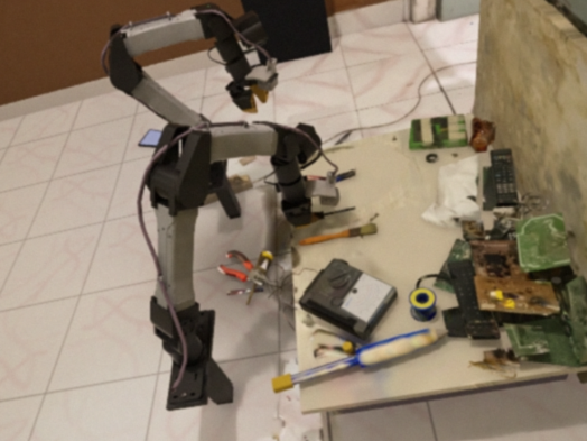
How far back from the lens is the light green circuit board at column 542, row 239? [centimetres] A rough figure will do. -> 83 centimetres
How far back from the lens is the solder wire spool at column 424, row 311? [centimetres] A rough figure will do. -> 85 centimetres
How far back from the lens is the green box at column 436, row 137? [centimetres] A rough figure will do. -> 120 centimetres
